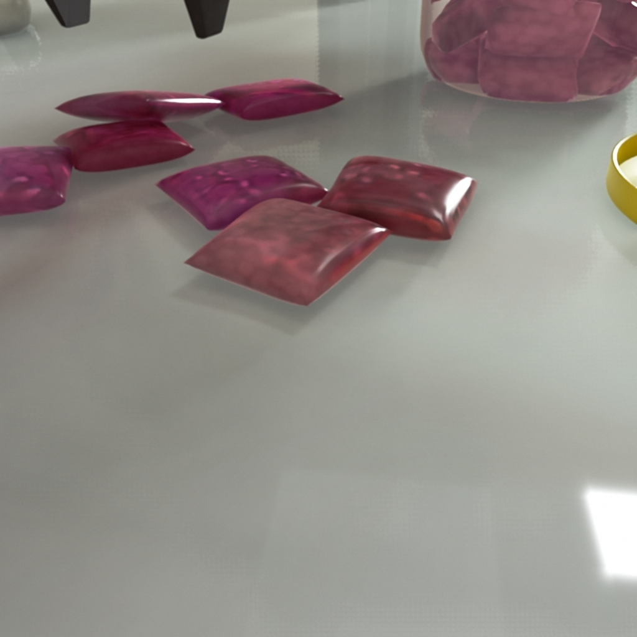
### If you measured from the camera, how much farther would the point at (223, 96) be than the point at (227, 237)?
By about 5 in.

### Distance from camera: which is greater, the pinkish-red packet at (295, 270) or the point at (440, 180)?
The point at (440, 180), by depth.

### At what distance from the camera does the point at (256, 277) appear?
Maybe 7 in.

### Figure out whether the point at (51, 191) or the point at (267, 223) is nearer the camera.
Should be the point at (267, 223).

### Depth estimate for the point at (401, 190), please.
8 in.

### Determine the distance from the point at (440, 180) to the pinkish-red packet at (295, 270).
~3 in

